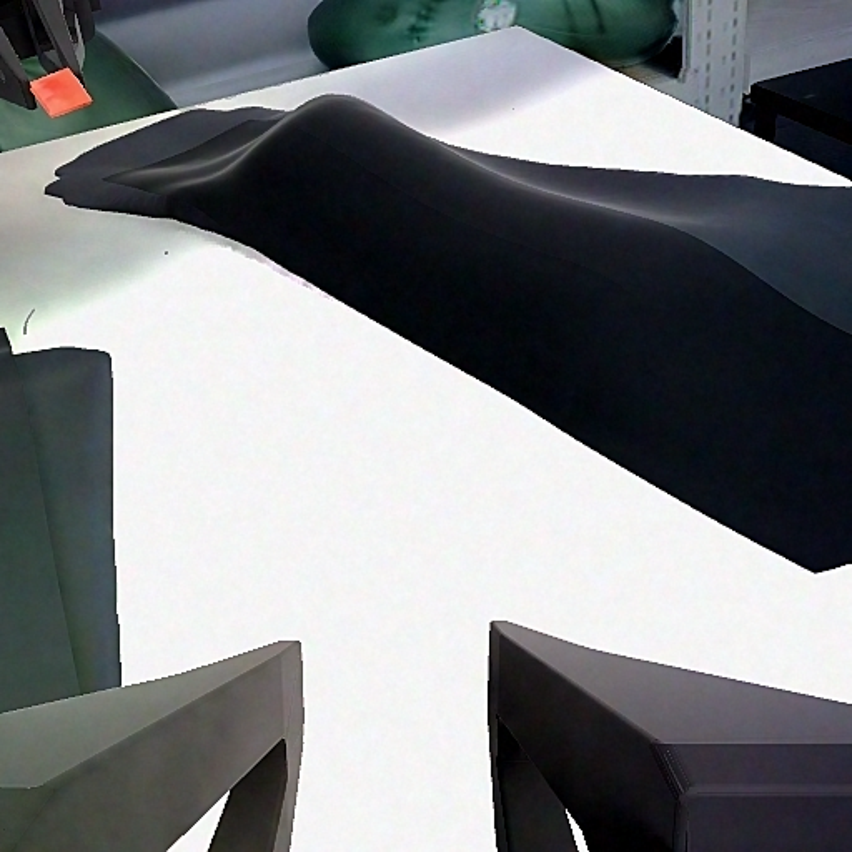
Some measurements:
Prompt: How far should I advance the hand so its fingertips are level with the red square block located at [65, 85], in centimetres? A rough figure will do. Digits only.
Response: 25

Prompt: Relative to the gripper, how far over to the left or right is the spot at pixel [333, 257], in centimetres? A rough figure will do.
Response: left: 4

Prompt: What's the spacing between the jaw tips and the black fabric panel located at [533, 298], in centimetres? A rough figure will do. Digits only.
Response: 27

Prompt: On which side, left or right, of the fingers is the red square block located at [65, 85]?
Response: left

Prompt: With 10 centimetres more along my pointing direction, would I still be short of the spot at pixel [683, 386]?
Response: yep

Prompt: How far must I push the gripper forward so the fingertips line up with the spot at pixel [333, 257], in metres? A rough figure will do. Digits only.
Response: 0.36

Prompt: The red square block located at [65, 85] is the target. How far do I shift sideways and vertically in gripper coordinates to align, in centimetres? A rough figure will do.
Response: left: 13, up: 10

